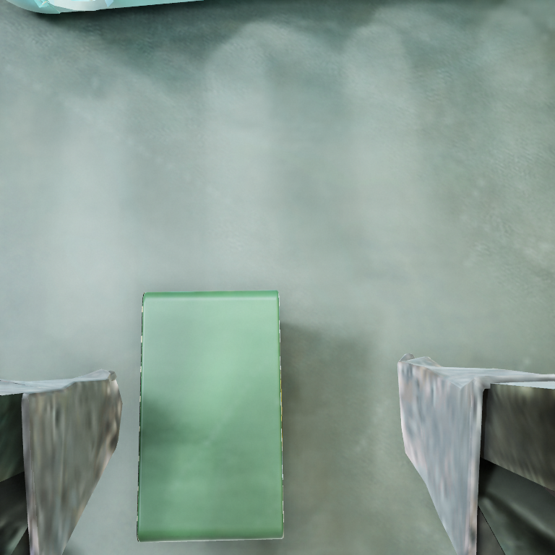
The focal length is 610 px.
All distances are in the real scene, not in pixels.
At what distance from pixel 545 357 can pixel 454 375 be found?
0.204 ft

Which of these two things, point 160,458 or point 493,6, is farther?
point 493,6

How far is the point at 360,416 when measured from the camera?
0.417ft

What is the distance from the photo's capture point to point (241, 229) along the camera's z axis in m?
0.135

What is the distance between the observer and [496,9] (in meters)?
0.147

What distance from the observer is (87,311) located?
0.130 metres

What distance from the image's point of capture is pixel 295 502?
0.124 m

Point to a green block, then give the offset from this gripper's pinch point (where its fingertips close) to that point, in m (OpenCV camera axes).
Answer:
[222,345], offset (-0.005, -0.007, -0.006)

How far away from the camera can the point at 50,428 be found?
0.230 ft

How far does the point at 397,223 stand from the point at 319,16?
54mm

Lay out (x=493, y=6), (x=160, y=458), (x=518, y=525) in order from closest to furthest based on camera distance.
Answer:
(x=518, y=525), (x=160, y=458), (x=493, y=6)

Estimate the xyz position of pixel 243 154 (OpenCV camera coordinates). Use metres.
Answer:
(-0.008, -0.028, 0.138)

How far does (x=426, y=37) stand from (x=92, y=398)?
11.3cm

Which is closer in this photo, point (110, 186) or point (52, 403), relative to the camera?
point (52, 403)

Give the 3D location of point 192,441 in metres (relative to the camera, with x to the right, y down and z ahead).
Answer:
(-0.012, 0.024, 0.089)

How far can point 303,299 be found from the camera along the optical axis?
13.2 cm

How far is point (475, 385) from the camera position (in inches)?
2.64

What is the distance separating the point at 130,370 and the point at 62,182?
0.045 m
